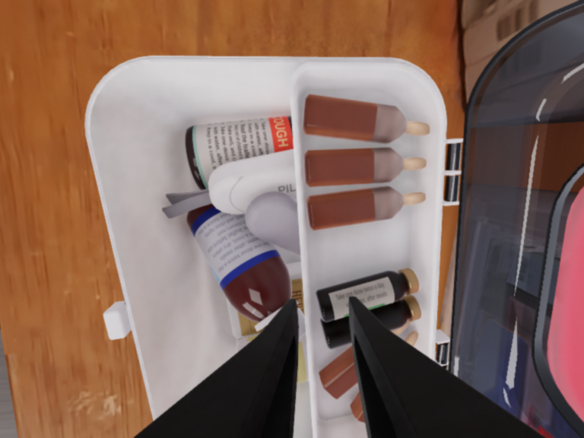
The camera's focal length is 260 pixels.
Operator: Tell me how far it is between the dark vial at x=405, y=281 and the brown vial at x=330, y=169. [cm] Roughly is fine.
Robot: It's about 7cm.
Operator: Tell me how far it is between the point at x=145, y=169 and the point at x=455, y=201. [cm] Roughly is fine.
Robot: It's about 16cm.
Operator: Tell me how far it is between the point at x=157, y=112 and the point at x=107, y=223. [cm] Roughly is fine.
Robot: It's about 7cm.
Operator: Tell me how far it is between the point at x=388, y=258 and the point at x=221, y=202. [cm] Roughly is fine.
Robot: It's about 11cm.
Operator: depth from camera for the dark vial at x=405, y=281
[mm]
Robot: 137mm from the camera.
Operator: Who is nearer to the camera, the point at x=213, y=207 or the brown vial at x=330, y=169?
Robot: The brown vial at x=330, y=169 sits closer.
